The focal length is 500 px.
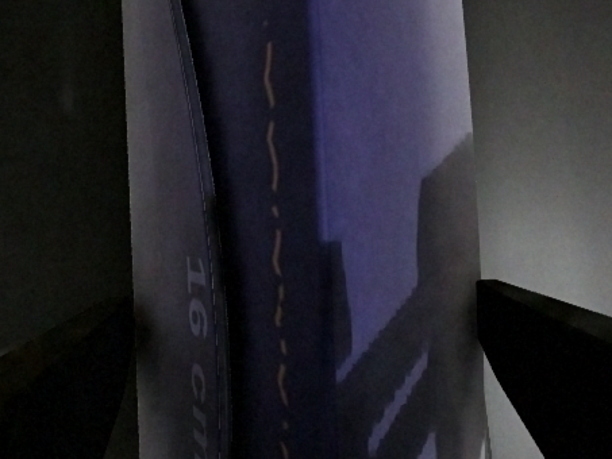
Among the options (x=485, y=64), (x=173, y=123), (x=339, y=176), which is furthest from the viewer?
(x=485, y=64)

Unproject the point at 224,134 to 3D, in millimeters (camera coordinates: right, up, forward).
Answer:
(-12, 14, 72)

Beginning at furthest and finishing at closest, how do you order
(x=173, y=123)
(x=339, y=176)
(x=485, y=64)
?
(x=485, y=64) → (x=173, y=123) → (x=339, y=176)

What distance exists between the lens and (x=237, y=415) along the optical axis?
0.239ft

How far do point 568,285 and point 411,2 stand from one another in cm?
9.7

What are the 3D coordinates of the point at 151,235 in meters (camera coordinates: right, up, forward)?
(-0.029, -0.001, 0.092)

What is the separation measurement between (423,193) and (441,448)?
1.66 inches

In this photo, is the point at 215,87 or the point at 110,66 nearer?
the point at 215,87

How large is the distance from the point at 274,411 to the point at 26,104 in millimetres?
121

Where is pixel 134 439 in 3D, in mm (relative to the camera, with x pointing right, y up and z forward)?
(-51, -62, 145)

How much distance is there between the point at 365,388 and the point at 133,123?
0.07 m

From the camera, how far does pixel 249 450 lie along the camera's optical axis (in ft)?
0.23

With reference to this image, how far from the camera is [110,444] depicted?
0.473ft

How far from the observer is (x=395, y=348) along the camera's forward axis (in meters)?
0.07

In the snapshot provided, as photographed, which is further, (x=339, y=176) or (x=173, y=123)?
(x=173, y=123)

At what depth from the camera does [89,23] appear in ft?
0.45

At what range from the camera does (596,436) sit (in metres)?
0.08

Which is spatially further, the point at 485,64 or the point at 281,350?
the point at 485,64

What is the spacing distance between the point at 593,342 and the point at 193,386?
6.0 cm

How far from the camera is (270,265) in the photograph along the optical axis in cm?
6.3

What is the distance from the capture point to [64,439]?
0.240 feet

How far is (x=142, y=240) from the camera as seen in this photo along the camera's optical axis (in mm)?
98

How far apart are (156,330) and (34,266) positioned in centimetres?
6.9
